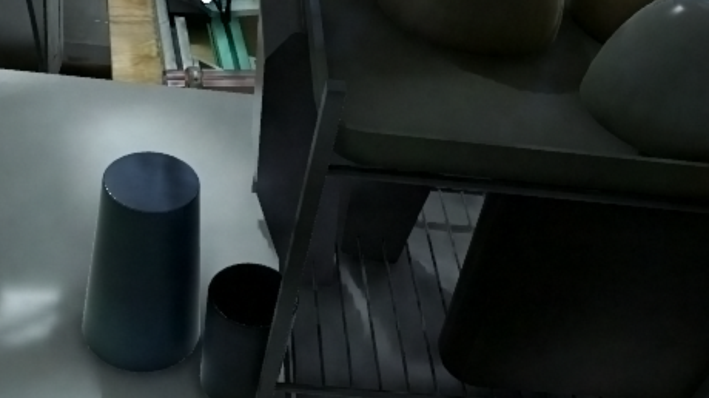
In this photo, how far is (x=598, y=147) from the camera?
0.466 metres

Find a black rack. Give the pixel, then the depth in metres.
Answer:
(344, 229), 0.664 metres

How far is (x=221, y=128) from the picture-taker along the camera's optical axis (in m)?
0.810

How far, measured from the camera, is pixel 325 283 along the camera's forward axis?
2.148 feet

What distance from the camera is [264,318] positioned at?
23.08 inches

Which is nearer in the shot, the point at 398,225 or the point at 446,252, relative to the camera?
the point at 398,225

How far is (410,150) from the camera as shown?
429 millimetres

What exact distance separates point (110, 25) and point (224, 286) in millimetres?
822

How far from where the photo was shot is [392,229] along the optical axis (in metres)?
0.669

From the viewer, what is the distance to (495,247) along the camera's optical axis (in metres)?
0.511

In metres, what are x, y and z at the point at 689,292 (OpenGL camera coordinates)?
(0.187, -0.054, -0.530)

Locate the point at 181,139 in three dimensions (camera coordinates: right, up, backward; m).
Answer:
(-0.156, 0.053, -0.785)

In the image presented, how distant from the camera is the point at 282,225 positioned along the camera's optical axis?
2.015ft

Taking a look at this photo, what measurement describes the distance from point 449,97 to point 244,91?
0.704 m

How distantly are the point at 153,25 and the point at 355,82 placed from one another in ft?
2.933

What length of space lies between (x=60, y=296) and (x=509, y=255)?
0.317m
